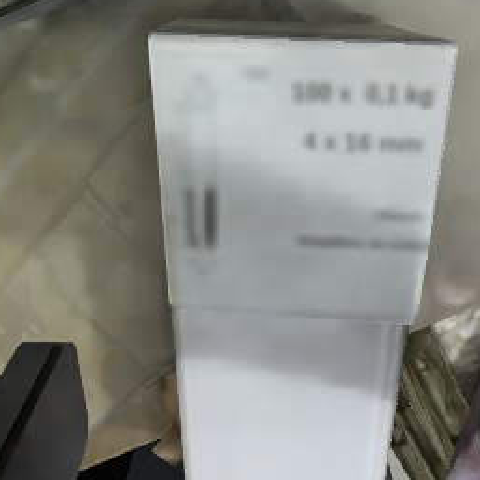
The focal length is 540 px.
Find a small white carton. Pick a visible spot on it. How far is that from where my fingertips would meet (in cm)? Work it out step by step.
Where the fingertips would meet: at (285, 390), depth ≈ 8.5 cm
Small white carton: at (279, 118), depth ≈ 7.3 cm
Forward = object depth − fingertip depth = 7.3 − 8.5 = -1.2 cm
Right of the fingertips ≈ -0.2 cm
Down from the fingertips ≈ -4.0 cm
Distance = √(forward² + right² + down²) = √((-1.2)² + (-0.2)² + (-4.0)²) = 4.2 cm
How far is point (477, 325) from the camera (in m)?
0.209
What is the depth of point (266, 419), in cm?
9.5
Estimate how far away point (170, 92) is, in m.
0.072
